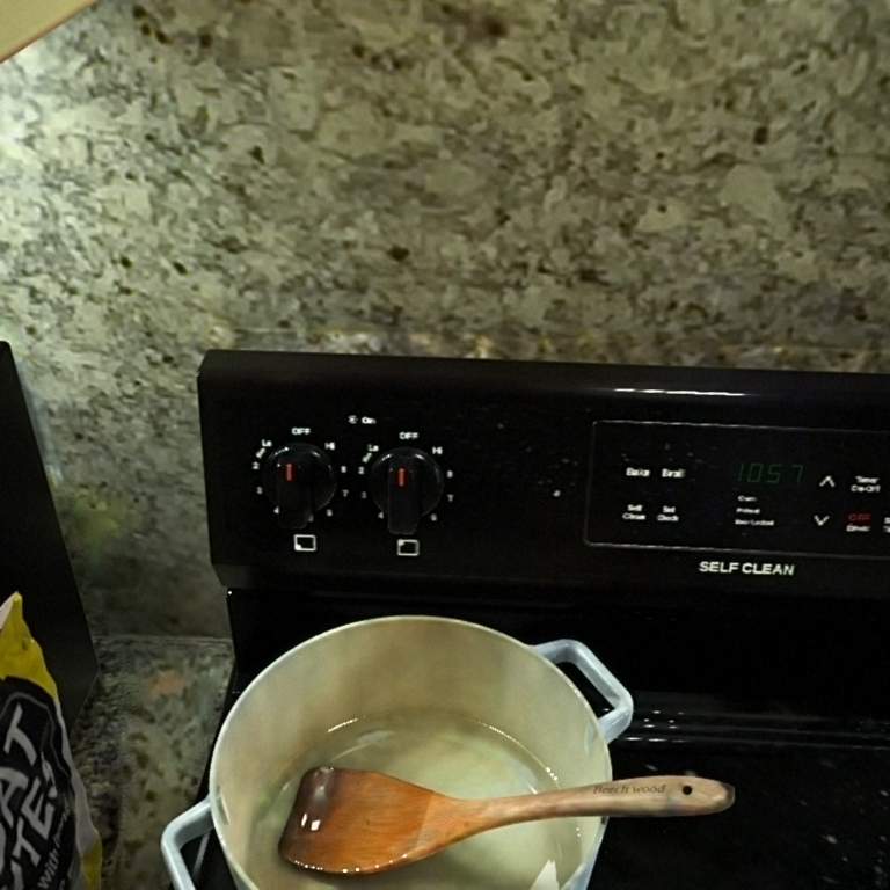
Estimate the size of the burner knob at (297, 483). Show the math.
True size ≈ 5.0 cm
Opposite edges: (268, 496), (334, 468)
Size in the image = √((334 - 268)² + (496 - 468)²) = 72 px
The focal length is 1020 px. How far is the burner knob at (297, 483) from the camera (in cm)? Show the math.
Distance = focal length × true size / size in the image = 1020 × 5.0 / 72 = 70.8 cm
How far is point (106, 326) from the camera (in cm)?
75.7
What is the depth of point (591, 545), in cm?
70.0
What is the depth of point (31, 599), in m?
0.76
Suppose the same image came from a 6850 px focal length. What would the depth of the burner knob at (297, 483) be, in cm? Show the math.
Distance = focal length × true size / size in the image = 6850 × 5.0 / 72 = 475.7 cm
